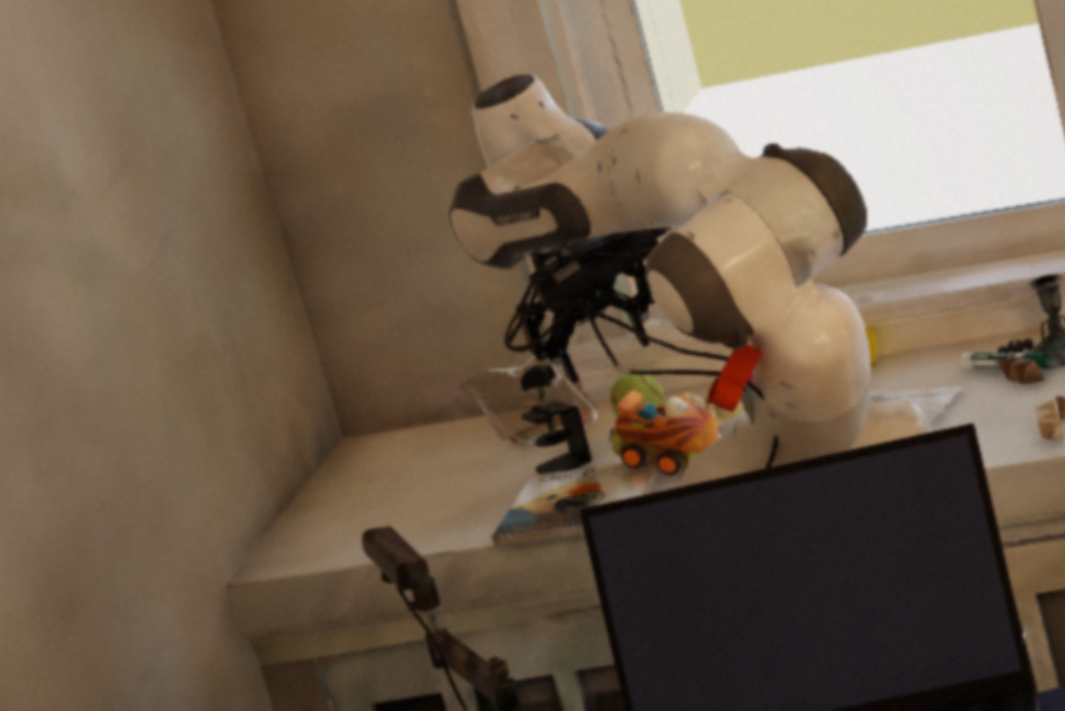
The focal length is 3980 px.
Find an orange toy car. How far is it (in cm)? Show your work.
Location: (669, 433)
Opposite edges: (658, 468), (671, 398)
Apparent size = sqrt((671 - 658)^2 + (468 - 398)^2) = 71 px
Real size: about 8.2 cm
Distance = focal length * real size / apparent size = 3980 * 8.2 / 71 = 459.7 cm
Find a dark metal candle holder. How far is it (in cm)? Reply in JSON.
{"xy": [1056, 348], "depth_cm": 450.9}
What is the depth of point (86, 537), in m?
4.18
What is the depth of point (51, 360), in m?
4.18
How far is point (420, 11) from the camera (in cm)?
472.8
